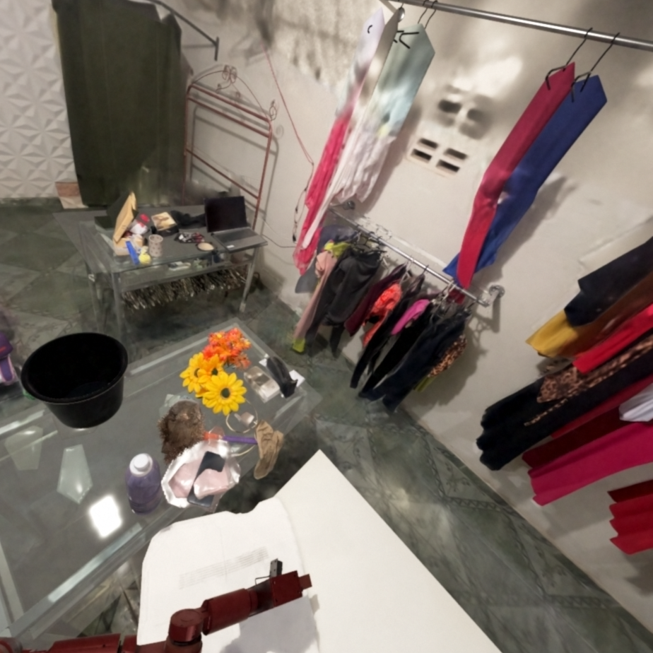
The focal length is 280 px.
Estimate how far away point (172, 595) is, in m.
0.64
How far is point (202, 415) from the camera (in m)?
1.01
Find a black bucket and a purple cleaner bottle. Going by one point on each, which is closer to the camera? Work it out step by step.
Black bucket: at (82, 363), depth ~ 94.1 cm
Purple cleaner bottle: at (146, 492), depth ~ 67.3 cm
Comparison: 67.3 < 94.1
Closer to the camera: purple cleaner bottle
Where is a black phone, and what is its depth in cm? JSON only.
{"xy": [208, 463], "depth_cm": 88.5}
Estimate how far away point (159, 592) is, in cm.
63.4
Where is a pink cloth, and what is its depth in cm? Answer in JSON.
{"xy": [179, 490], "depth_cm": 82.0}
